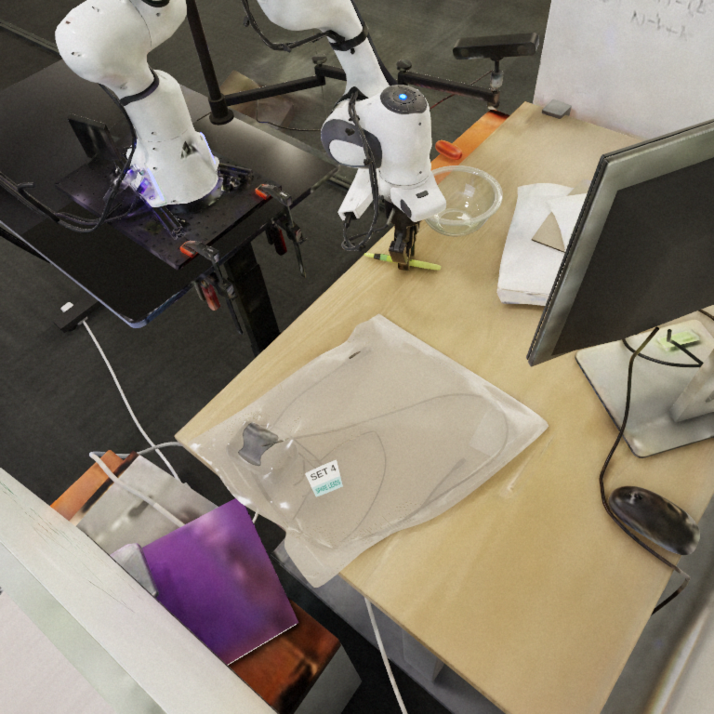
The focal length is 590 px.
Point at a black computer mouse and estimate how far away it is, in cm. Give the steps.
Pixel: (651, 521)
Opposite edges: (643, 536), (666, 499)
Size in pixels = sqrt((666 - 643)^2 + (536 - 499)^2) = 44 px
True size: about 6.1 cm
Depth = focal length * true size / size in pixels = 590 * 6.1 / 44 = 81.8 cm
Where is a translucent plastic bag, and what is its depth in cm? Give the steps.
Pixel: (382, 391)
Opposite edges: (261, 515), (469, 371)
Size in pixels = sqrt((469 - 261)^2 + (515 - 371)^2) = 253 px
True size: about 41.7 cm
Depth = focal length * true size / size in pixels = 590 * 41.7 / 253 = 97.2 cm
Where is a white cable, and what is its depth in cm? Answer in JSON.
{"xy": [99, 461], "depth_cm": 111.2}
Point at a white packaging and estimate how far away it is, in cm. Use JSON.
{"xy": [522, 276], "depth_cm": 107.7}
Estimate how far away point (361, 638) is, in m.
1.44
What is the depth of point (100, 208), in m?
1.30
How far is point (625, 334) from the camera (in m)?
0.77
